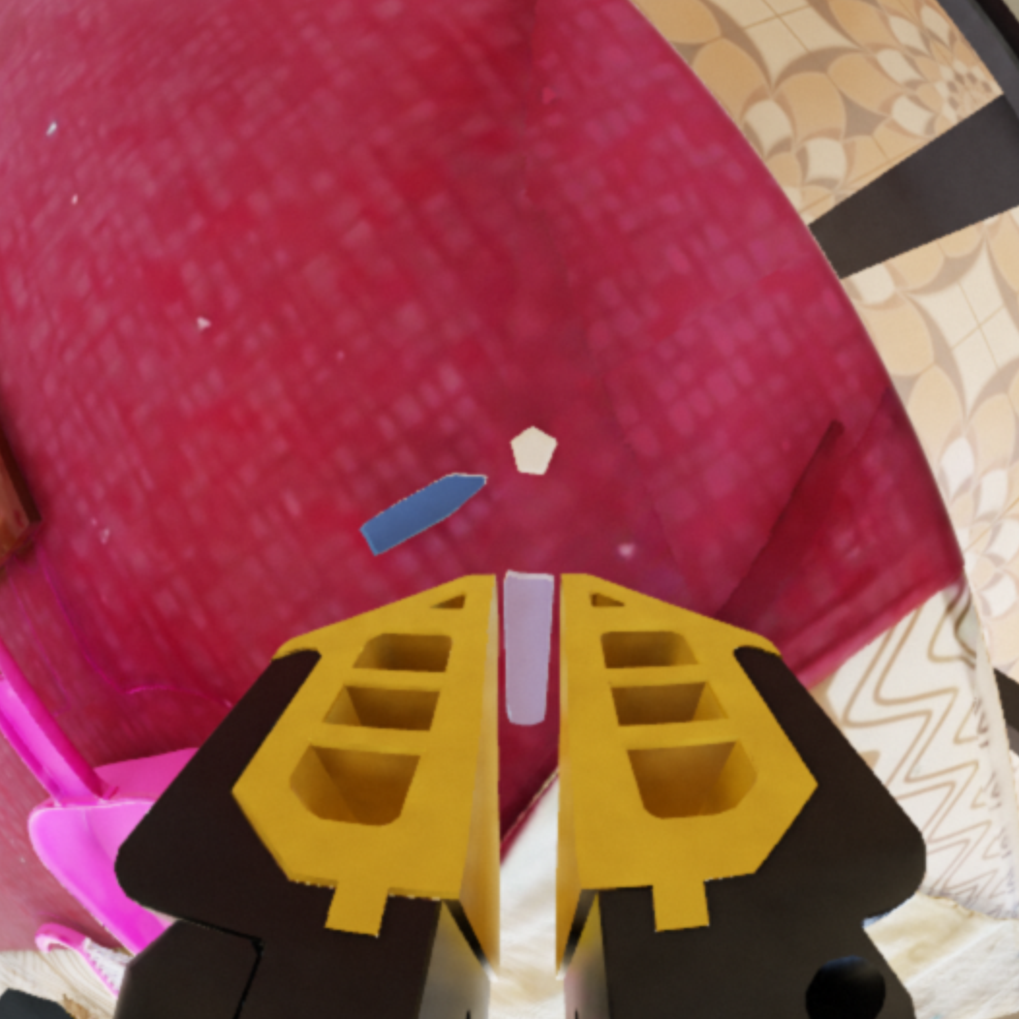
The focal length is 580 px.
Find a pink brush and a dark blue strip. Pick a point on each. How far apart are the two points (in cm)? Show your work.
Pink brush: at (113, 959), depth ≈ 14.4 cm
Dark blue strip: at (442, 493), depth ≈ 12.7 cm
Offset in the image plane ≈ 29.0 cm
Depth offset = 14.4 - 12.7 = 1.7 cm
Straight-line distance = sqrt(offset in the image plane^2 + depth offset^2) = sqrt(29.0^2 + 1.7^2) = 29.0 cm
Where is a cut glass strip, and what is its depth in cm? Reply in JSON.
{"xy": [531, 603], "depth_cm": 8.9}
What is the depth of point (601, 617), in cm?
7.3
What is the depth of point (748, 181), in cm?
12.4
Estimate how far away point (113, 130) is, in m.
0.126
